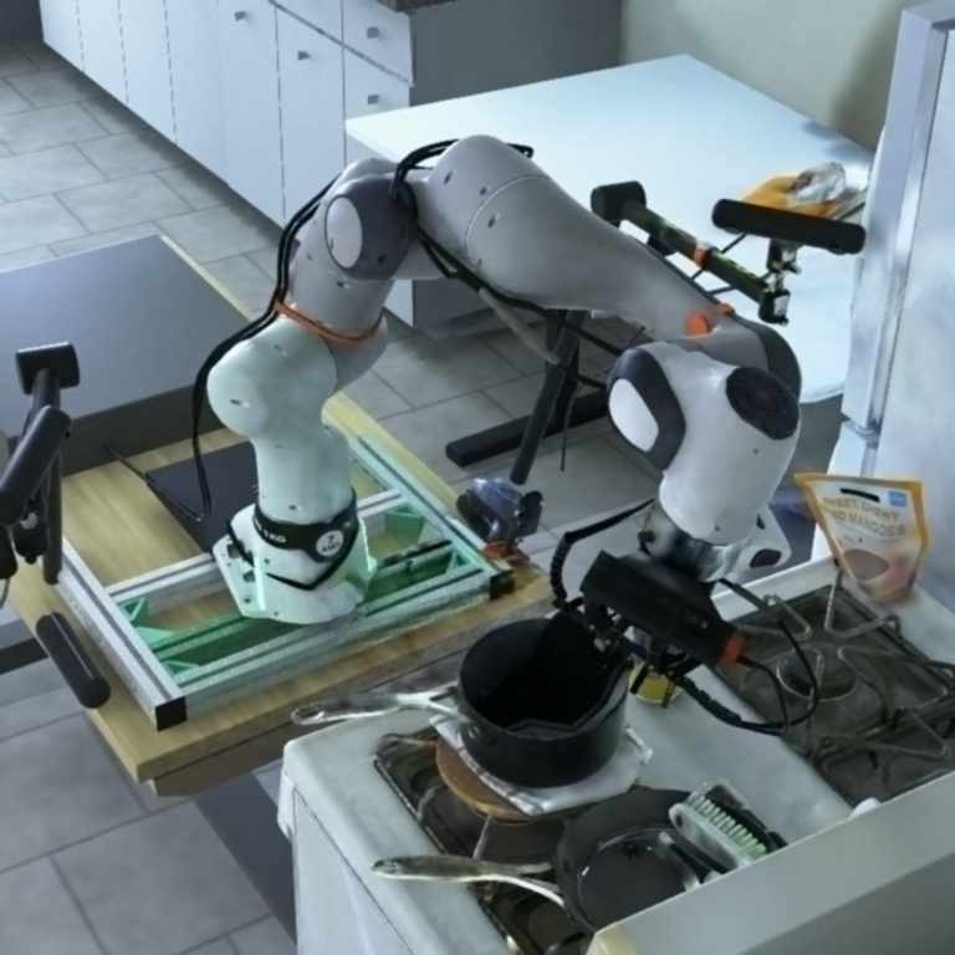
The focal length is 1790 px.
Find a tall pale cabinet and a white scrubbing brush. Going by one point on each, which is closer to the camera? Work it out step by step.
Tall pale cabinet: pixel (873, 279), depth ≈ 204.9 cm
White scrubbing brush: pixel (740, 847), depth ≈ 162.1 cm
Comparison: 162.1 < 204.9
Answer: white scrubbing brush
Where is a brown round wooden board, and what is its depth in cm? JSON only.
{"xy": [458, 784], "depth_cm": 173.3}
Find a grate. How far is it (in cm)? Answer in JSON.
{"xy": [418, 818], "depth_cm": 174.9}
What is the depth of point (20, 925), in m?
2.820
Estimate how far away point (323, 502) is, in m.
2.135
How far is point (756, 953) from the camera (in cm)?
130.2
